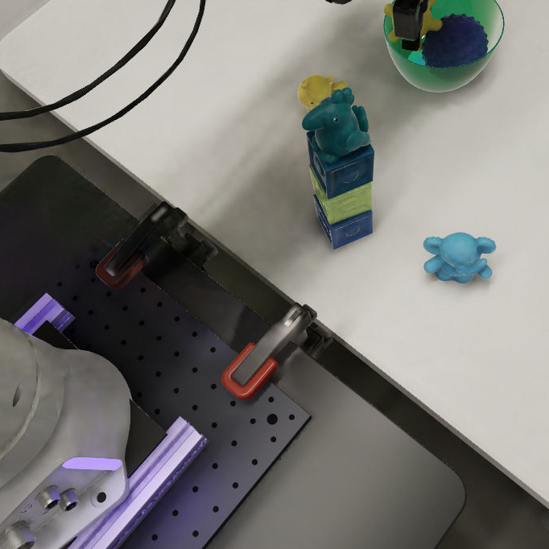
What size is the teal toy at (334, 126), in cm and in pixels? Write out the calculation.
True size: about 6.2 cm
Opposite edges: (312, 139), (364, 110)
Size in the image = sqrt((364 - 312)^2 + (139 - 110)^2) = 60 px
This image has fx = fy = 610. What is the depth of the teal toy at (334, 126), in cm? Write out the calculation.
Distance from the camera = focal length * true size / size in the image = 610 * 6.2 / 60 = 63.0 cm
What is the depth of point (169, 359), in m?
0.594
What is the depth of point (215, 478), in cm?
54.3
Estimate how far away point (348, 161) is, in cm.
61.8
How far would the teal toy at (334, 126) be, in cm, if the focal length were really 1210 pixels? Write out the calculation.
Distance from the camera = focal length * true size / size in the image = 1210 * 6.2 / 60 = 125.0 cm
